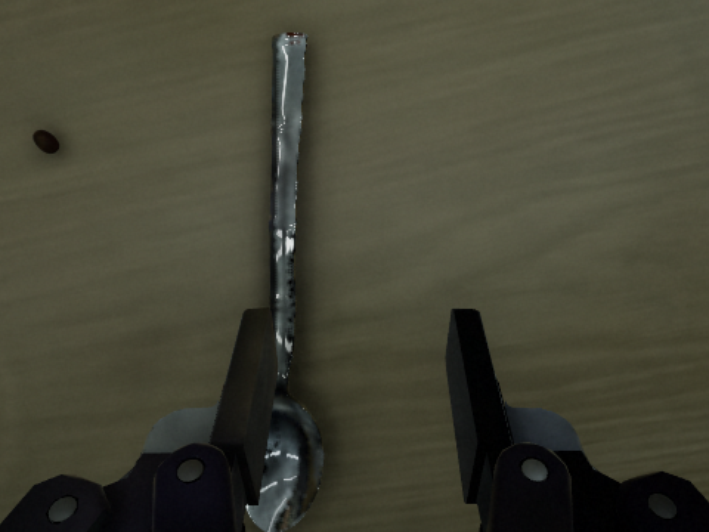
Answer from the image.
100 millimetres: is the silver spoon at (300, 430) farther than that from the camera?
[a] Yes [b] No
a
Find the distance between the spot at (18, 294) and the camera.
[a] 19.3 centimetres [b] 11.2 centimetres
a
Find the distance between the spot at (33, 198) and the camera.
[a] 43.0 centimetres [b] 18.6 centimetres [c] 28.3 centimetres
b
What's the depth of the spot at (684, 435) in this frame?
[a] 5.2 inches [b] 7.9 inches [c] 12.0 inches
b
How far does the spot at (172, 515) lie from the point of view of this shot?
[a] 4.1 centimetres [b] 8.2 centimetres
b
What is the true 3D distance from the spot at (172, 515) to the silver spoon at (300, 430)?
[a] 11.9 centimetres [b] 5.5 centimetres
a
